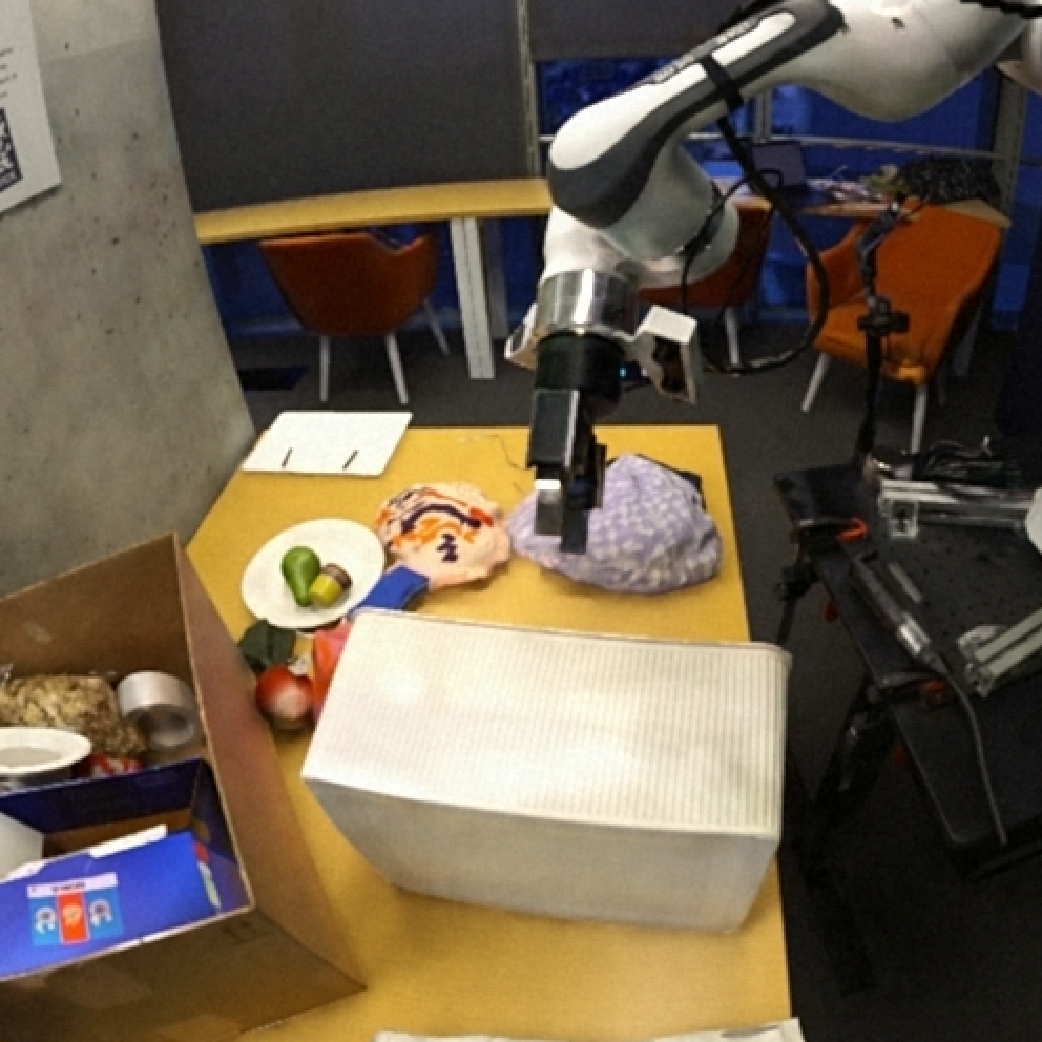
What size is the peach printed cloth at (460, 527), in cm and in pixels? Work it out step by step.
Actual size ≈ 18.3 cm
Edges: (388, 552), (503, 514)
Apparent size = √((503 - 388)² + (552 - 514)²) = 121 px
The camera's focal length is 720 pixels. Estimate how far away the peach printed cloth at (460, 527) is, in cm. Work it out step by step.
Depth = focal length × actual size / apparent size = 720 × 18.3 / 121 = 108.9 cm
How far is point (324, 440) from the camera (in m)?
1.30
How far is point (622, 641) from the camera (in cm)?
55.5
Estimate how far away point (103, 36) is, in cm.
75.2
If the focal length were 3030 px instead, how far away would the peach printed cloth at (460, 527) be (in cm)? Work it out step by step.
Depth = focal length × actual size / apparent size = 3030 × 18.3 / 121 = 458.3 cm
